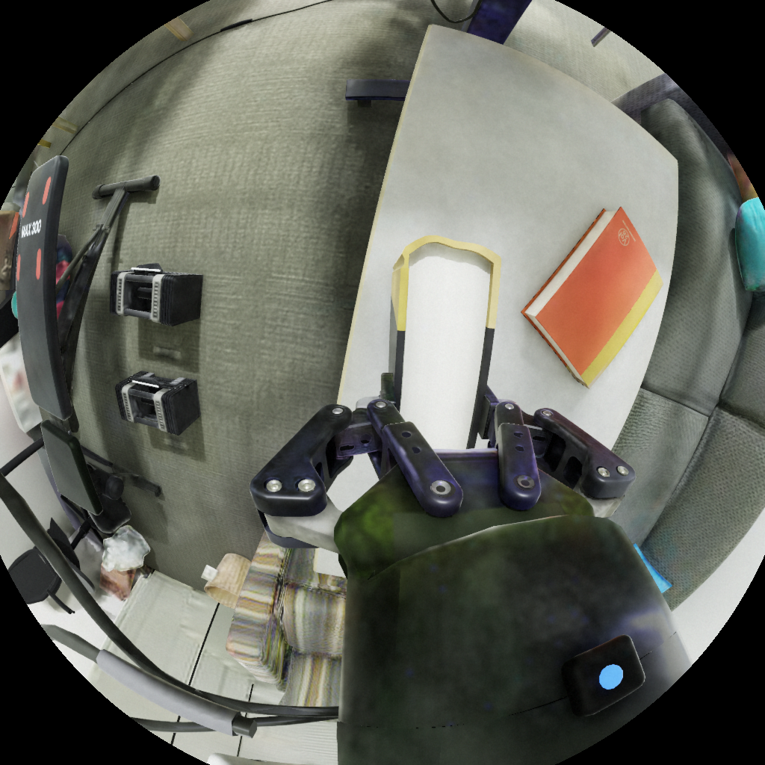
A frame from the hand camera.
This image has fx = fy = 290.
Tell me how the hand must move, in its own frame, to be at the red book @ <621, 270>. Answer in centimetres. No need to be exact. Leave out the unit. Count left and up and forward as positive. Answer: [-32, +10, +19]
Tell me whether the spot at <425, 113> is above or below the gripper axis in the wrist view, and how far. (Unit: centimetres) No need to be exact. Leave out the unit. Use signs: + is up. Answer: +29
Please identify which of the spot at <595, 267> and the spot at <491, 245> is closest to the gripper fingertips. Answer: spot at <491, 245>
